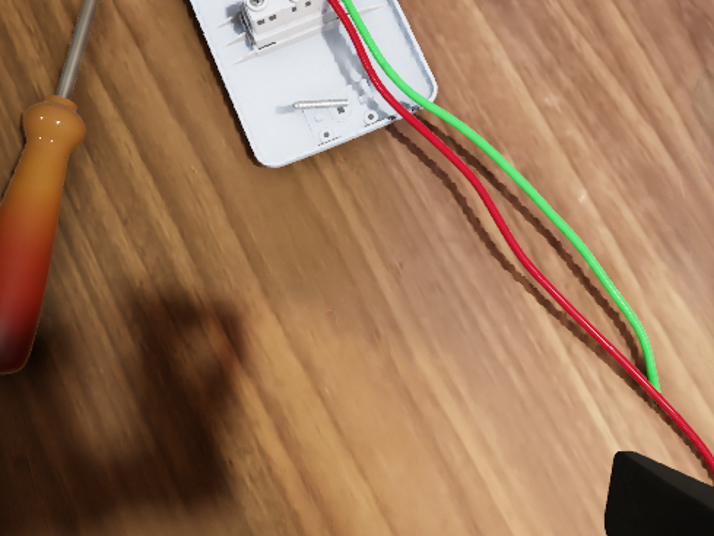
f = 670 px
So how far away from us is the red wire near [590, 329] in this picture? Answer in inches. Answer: 10.2 inches
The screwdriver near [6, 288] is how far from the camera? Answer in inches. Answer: 9.7 inches
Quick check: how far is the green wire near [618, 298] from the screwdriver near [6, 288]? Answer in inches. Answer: 9.1 inches
